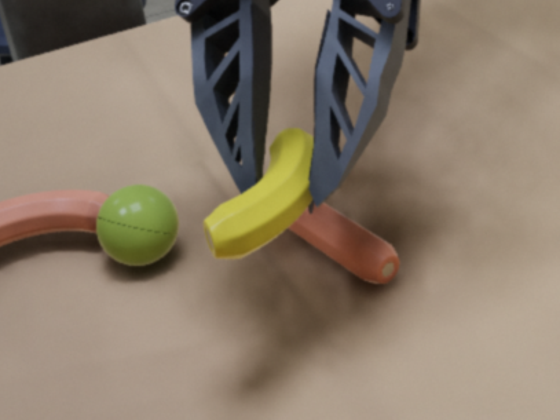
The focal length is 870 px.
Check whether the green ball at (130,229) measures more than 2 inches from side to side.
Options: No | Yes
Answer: No
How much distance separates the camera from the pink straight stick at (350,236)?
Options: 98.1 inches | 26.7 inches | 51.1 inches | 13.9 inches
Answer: 13.9 inches
